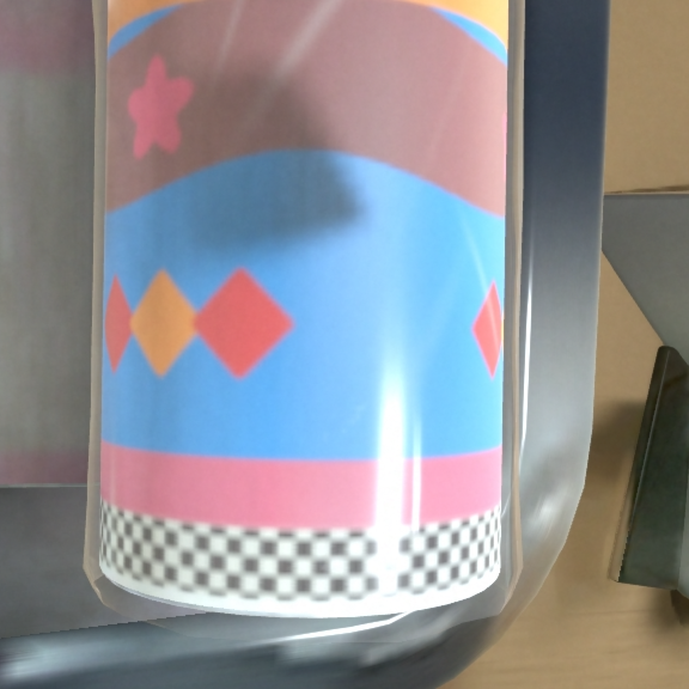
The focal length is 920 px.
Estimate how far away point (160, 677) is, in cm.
15.9
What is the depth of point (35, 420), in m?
0.175
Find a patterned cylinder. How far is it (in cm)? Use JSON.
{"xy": [366, 372], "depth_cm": 12.4}
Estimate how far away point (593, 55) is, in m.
0.183
